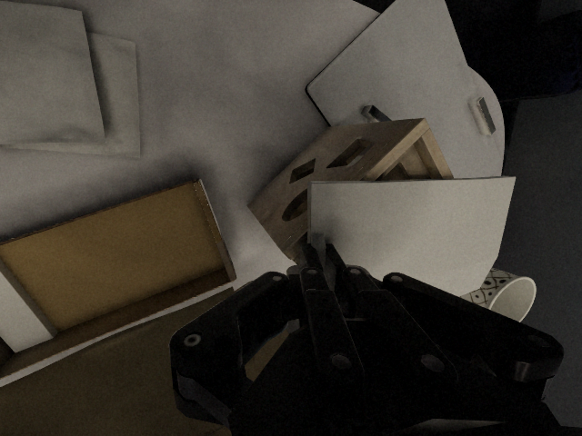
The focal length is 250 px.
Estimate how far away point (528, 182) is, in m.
1.289
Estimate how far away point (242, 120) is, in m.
0.275
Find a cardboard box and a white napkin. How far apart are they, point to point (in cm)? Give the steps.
Cardboard box: at (77, 289), depth ≈ 27.4 cm
White napkin: at (42, 54), depth ≈ 20.0 cm
Gap in the image plane ≈ 21.4 cm
Depth gap = 27.4 − 20.0 = 7.4 cm
Total distance = √(gap in the image plane² + depth gap²) = √(21.4² + 7.4²) = 22.6 cm
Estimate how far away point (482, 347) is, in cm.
8.6
